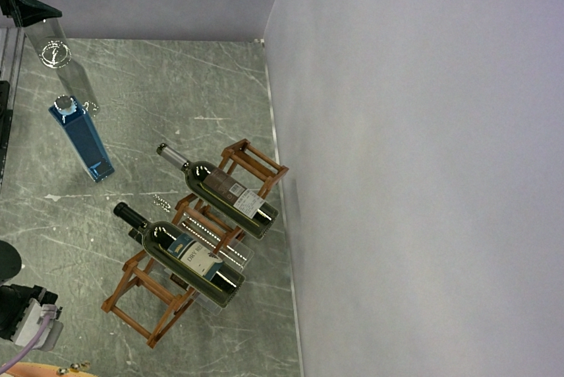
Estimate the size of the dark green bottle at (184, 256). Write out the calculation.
True size ≈ 29.4 cm
Edge pixels: (115, 206), (235, 294)
Size in the image = √((235 − 115)² + (294 − 206)²) = 149 px
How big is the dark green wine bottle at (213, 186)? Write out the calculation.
True size ≈ 29.3 cm
Edge pixels: (158, 146), (270, 227)
Size in the image = √((270 − 158)² + (227 − 146)²) = 138 px
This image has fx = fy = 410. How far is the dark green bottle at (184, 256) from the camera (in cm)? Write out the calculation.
Distance = focal length × true size / size in the image = 410 × 29.4 / 149 = 80.9 cm
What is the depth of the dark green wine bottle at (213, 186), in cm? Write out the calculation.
Distance = focal length × true size / size in the image = 410 × 29.3 / 138 = 87.1 cm
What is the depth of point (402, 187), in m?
0.48
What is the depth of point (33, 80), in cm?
114.6
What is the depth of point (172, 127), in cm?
115.1
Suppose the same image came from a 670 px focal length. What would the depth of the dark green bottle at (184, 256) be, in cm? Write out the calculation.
Distance = focal length × true size / size in the image = 670 × 29.4 / 149 = 132.2 cm
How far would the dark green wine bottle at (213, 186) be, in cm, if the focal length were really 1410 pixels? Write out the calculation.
Distance = focal length × true size / size in the image = 1410 × 29.3 / 138 = 299.4 cm
